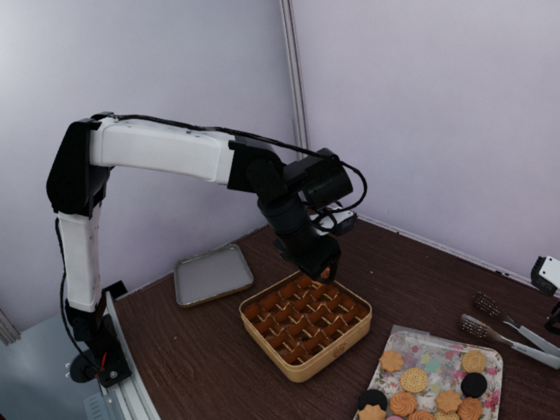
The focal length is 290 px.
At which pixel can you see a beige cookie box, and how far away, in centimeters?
(331, 354), 41.9 centimeters

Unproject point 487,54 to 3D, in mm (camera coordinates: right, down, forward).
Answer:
(419, -315, 410)

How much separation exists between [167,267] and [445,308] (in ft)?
2.350

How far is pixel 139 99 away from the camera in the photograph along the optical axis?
23.43 inches

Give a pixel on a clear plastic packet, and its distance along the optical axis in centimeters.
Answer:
(436, 364), 37.6 centimeters

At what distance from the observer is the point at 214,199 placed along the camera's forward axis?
0.811 metres

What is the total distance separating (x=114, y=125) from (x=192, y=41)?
1.551 ft

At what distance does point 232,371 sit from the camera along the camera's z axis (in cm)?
44.0

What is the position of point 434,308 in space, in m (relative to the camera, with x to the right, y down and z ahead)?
(0.307, 0.196, 0.489)

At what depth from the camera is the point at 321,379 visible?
406 mm

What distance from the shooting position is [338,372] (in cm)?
41.4

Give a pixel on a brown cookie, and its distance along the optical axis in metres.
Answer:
[445, 401], 0.306 metres

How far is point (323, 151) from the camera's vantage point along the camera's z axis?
384mm

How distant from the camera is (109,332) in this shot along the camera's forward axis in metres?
0.466

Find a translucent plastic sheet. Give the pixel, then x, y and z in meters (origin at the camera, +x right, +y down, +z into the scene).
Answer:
(412, 353), at (0.225, 0.243, 0.408)

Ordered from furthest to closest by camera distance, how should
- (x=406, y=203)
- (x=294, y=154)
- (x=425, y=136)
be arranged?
(x=294, y=154) → (x=406, y=203) → (x=425, y=136)

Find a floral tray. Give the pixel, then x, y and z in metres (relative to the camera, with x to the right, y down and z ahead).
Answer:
[494,400], at (0.326, 0.291, 0.280)

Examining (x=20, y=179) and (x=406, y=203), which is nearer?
(x=20, y=179)

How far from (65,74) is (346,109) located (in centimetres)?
73.7

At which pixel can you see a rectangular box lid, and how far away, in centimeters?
[235,271], 68.9 centimeters

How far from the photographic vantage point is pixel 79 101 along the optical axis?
505mm

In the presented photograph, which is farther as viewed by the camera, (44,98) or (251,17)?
(251,17)

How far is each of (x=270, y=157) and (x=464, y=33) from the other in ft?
1.658
